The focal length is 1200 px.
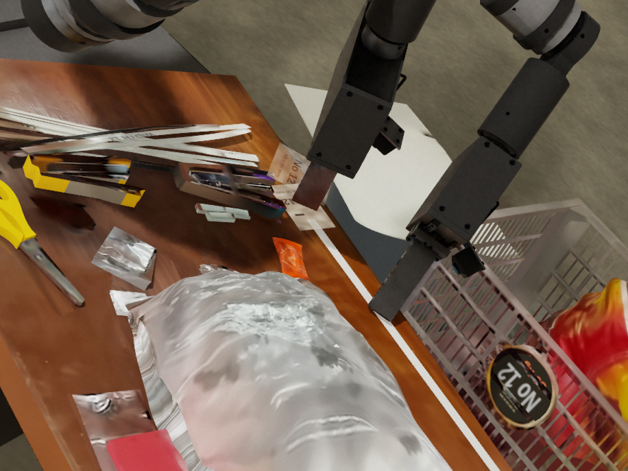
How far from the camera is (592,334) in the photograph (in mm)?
1359

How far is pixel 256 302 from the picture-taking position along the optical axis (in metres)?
0.919

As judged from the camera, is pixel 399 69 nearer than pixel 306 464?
No

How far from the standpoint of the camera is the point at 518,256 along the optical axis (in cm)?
170.7

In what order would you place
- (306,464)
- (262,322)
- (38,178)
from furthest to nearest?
(38,178) > (262,322) > (306,464)

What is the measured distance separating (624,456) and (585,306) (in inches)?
7.03

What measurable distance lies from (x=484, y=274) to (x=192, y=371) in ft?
2.012

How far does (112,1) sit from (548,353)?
2.568 feet

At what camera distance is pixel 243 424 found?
0.851 meters

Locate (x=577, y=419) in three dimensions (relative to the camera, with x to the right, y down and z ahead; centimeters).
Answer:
(30.5, 21.3, 138.3)

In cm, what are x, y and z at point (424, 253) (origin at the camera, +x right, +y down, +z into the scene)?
(10.0, 1.6, 109.1)

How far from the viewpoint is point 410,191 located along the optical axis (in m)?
1.679

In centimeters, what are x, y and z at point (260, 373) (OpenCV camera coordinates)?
(-3.9, 10.1, 87.3)

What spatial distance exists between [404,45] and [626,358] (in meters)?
0.513

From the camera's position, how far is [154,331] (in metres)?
0.891

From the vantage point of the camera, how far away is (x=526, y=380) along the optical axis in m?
1.385

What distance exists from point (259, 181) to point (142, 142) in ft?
0.385

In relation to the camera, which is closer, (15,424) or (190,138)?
(190,138)

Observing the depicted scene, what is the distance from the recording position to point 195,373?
86.7cm

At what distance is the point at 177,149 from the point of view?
3.669 ft

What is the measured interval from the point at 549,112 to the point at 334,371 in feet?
1.179

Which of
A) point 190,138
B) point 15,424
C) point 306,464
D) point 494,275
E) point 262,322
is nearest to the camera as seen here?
point 306,464

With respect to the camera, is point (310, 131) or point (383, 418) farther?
point (310, 131)
